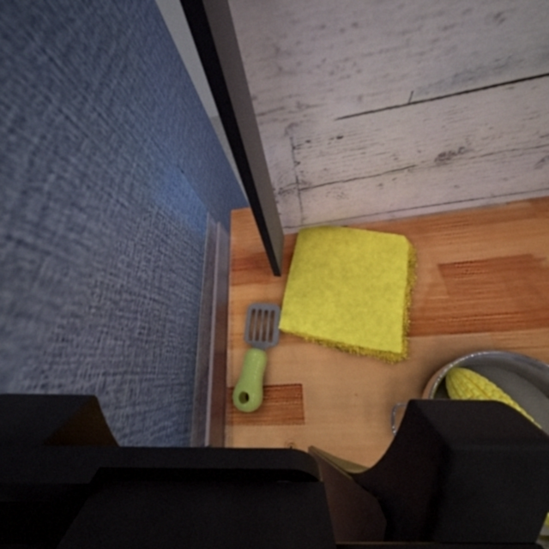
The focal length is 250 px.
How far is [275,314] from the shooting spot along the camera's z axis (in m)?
0.23

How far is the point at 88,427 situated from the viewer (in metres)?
0.04

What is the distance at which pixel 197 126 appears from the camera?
29.3 centimetres

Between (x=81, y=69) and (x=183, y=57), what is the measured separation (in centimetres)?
175.9

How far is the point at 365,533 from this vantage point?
0.209ft

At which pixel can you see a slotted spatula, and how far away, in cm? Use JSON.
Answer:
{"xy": [248, 374], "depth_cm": 20.4}

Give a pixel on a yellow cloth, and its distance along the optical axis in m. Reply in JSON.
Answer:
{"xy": [323, 280], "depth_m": 0.230}

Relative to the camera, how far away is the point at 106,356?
13.6 centimetres

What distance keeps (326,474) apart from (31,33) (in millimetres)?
229

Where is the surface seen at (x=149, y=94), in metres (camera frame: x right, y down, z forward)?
(-0.100, -0.144, 0.203)

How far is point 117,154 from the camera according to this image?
0.16 m

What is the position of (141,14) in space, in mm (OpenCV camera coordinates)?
(-107, -211, 205)

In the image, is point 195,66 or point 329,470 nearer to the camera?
point 329,470

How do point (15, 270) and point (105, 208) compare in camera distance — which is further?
point (105, 208)

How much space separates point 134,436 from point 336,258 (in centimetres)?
19.8

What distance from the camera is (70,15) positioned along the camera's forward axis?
137 mm

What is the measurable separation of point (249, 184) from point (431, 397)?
177mm

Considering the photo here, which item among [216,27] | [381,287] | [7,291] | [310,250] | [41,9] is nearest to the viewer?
[216,27]

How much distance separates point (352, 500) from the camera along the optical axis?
0.236 feet
